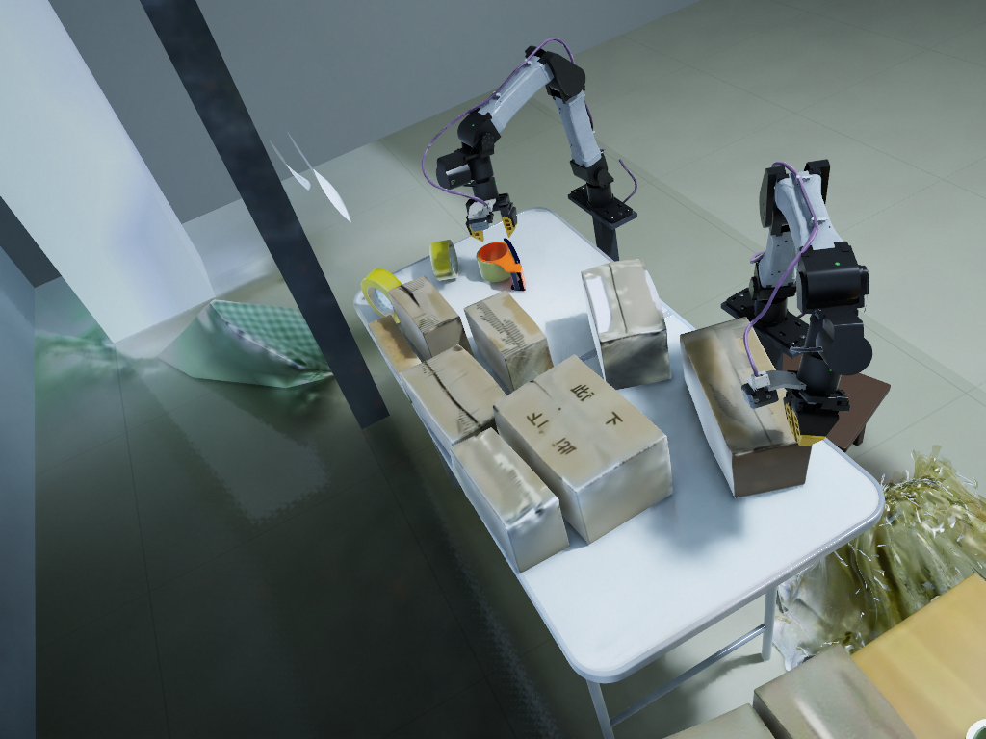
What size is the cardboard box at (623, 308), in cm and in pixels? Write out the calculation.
Real size ≈ 26.6 cm
Endpoints: (612, 261), (642, 384)
Size in the image = √((642 - 612)² + (384 - 261)²) = 127 px
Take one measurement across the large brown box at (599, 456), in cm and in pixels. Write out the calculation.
Real size ≈ 29.9 cm
Endpoints: (536, 377), (643, 511)
Size in the image = √((643 - 536)² + (511 - 377)²) = 171 px
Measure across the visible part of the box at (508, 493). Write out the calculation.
Real size ≈ 24.5 cm
Endpoints: (470, 438), (552, 556)
Size in the image = √((552 - 470)² + (556 - 438)²) = 144 px
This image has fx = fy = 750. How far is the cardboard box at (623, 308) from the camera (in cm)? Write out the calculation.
Distance from the camera = focal length · real size / size in the image = 750 · 26.6 / 127 = 157.1 cm
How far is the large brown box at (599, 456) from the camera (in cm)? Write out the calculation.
Distance from the camera = focal length · real size / size in the image = 750 · 29.9 / 171 = 131.1 cm
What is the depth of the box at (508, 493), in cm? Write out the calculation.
Distance from the camera = focal length · real size / size in the image = 750 · 24.5 / 144 = 127.6 cm
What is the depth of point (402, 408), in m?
2.67
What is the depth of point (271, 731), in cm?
193.5
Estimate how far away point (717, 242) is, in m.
2.94
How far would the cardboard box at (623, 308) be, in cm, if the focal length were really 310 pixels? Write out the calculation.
Distance from the camera = focal length · real size / size in the image = 310 · 26.6 / 127 = 64.9 cm
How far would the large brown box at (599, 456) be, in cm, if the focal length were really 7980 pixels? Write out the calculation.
Distance from the camera = focal length · real size / size in the image = 7980 · 29.9 / 171 = 1395.3 cm
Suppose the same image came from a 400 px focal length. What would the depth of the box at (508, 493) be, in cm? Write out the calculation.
Distance from the camera = focal length · real size / size in the image = 400 · 24.5 / 144 = 68.1 cm
